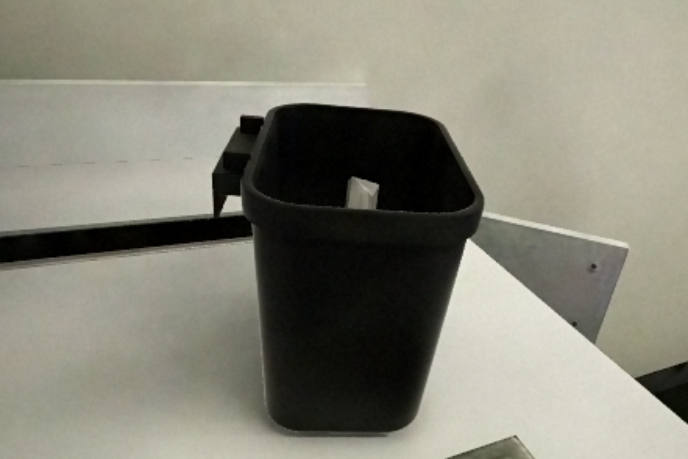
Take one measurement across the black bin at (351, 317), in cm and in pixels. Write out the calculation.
Real span ~ 23.7 cm
Opposite edges: (348, 106), (348, 432)
Span in the image = 432 - 106 = 326 px
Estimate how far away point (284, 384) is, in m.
0.333
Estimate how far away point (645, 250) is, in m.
1.351
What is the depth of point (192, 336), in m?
0.429
